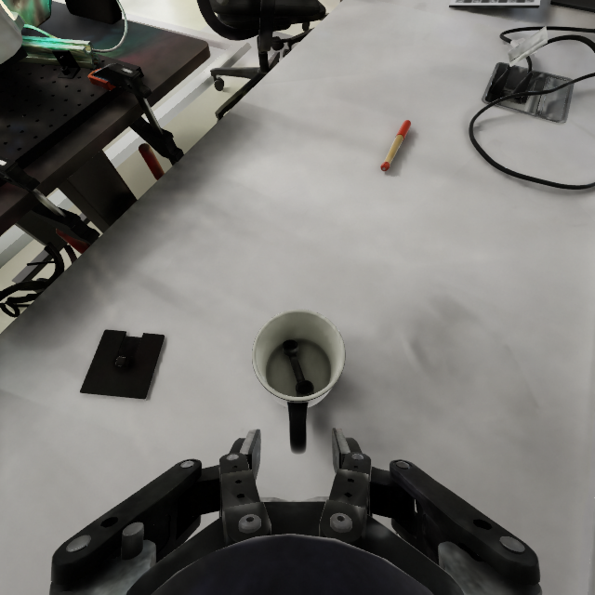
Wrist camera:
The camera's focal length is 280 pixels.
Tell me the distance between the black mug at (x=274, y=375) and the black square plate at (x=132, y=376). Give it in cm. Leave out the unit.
16.8
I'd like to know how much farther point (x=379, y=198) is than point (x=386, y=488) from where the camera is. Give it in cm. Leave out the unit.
33.3
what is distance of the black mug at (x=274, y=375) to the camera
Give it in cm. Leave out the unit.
32.6
